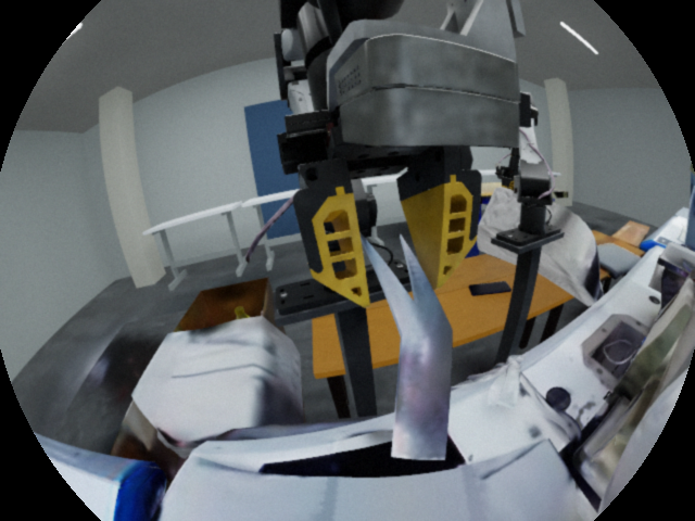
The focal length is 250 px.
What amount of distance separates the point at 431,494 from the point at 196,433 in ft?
1.356

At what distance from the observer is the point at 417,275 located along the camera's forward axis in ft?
0.480

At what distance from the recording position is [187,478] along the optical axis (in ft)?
0.358

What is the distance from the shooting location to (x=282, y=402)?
471 mm

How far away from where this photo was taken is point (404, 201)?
0.521 ft

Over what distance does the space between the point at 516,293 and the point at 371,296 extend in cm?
42.3

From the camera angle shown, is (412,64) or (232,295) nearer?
(412,64)

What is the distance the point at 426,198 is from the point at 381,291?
214 millimetres

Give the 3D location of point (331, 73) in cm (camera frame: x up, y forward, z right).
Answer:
(6.4, 6.7, -0.5)

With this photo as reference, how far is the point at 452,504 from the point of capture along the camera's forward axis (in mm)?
88

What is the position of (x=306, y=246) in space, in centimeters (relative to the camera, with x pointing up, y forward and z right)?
(0.6, 10.6, -1.8)

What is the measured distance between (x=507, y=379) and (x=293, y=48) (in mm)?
441

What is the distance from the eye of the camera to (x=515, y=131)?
0.146 feet

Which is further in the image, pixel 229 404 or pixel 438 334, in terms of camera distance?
pixel 229 404

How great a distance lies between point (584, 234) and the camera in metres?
0.449

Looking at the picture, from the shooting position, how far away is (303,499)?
0.106 metres

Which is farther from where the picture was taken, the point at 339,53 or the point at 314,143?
the point at 314,143

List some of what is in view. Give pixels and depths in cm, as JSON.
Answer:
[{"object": "black smartphone", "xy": [502, 288], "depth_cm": 81.6}]
